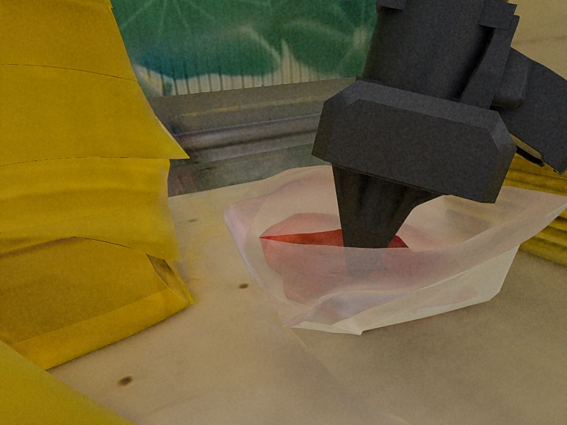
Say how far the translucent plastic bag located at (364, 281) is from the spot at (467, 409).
2.6 inches
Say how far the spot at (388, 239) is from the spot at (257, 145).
15.3 inches
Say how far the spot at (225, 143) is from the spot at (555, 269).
15.9 inches
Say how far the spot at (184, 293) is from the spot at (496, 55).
8.7 inches
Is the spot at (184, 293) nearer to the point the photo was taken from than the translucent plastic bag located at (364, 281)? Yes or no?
no
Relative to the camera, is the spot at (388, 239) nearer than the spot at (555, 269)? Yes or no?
yes
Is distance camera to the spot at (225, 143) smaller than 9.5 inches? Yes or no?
no
